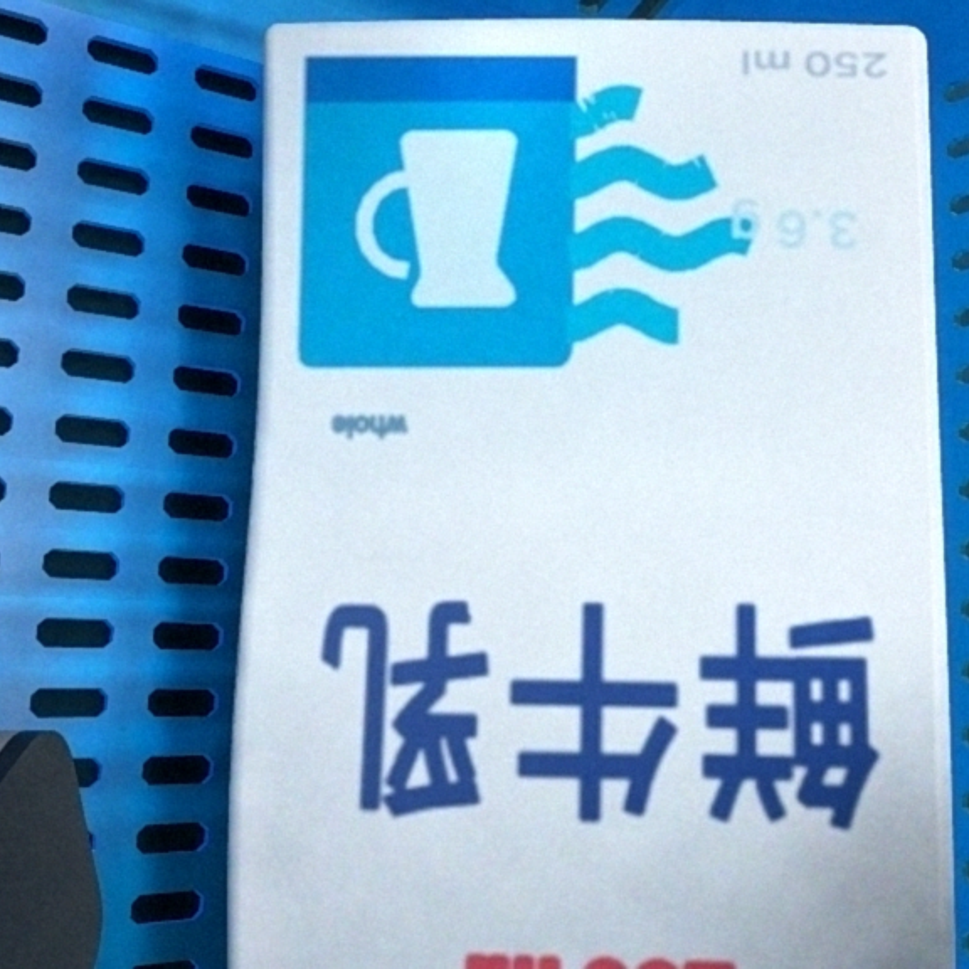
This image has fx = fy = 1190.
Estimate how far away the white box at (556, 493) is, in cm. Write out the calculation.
True span ≈ 6.5 cm
Edges: (250, 493), (942, 493)
Apparent span = 942 - 250 = 692 px
Depth = focal length * true span / apparent span = 1190 * 6.5 / 692 = 11.2 cm
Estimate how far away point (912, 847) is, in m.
0.10
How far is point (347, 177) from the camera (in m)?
0.12
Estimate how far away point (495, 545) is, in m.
0.11
